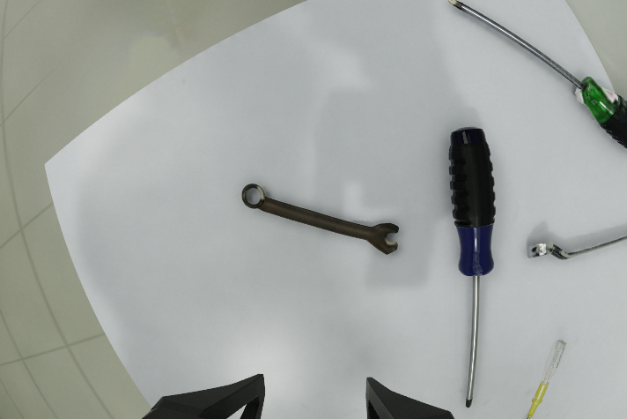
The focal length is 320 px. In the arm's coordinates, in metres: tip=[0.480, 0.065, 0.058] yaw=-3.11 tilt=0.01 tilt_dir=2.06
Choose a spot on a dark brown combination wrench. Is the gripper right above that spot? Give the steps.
Dark brown combination wrench: at (343, 227)
Where the gripper would land: (322, 320)
Gap right in the picture ≈ 0.018 m
Gap up in the picture ≈ 0.079 m
Picture right, in the arm's axes = (cos(yaw), sin(yaw)) = (cos(-3.11), sin(-3.11)) = (-1.000, -0.032)
Picture up, in the arm's axes = (-sin(yaw), cos(yaw)) = (0.032, -1.000)
Move = gap right × picture right + gap up × picture up = 0.018 × (-1.000, -0.032) + 0.079 × (0.032, -1.000) = (-0.015, -0.080) m
Goal = tip + move = (0.480, 0.065) + (-0.015, -0.080) = (0.465, -0.015) m
Distance to move = √((-0.015)² + (-0.080)²) = 0.081 m
Lined up (within 0.02 m)? 0.081 ≥ 0.02, so no
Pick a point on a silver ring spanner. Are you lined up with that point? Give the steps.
Silver ring spanner: at (537, 250)
Where the gripper would land: (322, 320)
Gap right in the picture ≈ 0.180 m
Gap up in the picture ≈ 0.052 m
Picture right, in the arm's axes = (cos(yaw), sin(yaw)) = (cos(-3.11), sin(-3.11)) = (-1.000, -0.032)
Picture up, in the arm's axes = (-sin(yaw), cos(yaw)) = (0.032, -1.000)
Move = gap right × picture right + gap up × picture up = 0.180 × (-1.000, -0.032) + 0.052 × (0.032, -1.000) = (-0.178, -0.058) m
Goal = tip + move = (0.480, 0.065) + (-0.178, -0.058) = (0.302, 0.007) m
Distance to move = √((-0.178)² + (-0.058)²) = 0.187 m
Lined up (within 0.02 m)? 0.187 ≥ 0.02, so no
